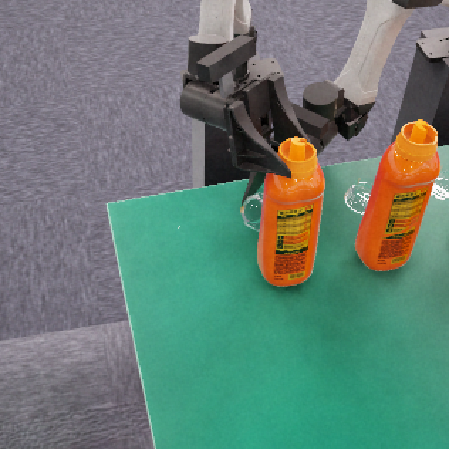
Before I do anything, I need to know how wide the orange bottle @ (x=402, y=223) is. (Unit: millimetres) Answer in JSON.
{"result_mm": 89}

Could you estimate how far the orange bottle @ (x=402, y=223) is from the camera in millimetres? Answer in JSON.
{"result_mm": 1026}

